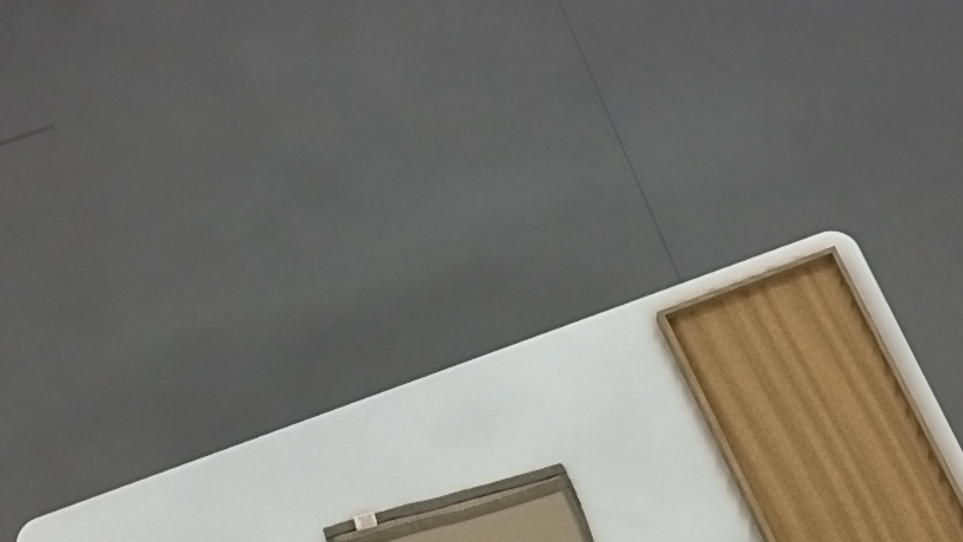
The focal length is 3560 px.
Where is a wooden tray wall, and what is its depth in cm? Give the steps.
Position in the image: (712, 298)
Endpoints: (665, 314), (831, 252)
Apparent size = sqrt((831 - 665)^2 + (314 - 252)^2) = 177 px
Physical size: about 24.2 cm
Depth = focal length * physical size / apparent size = 3560 * 24.2 / 177 = 486.7 cm
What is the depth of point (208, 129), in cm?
576.4
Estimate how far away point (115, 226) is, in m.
5.690
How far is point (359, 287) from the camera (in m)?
5.649
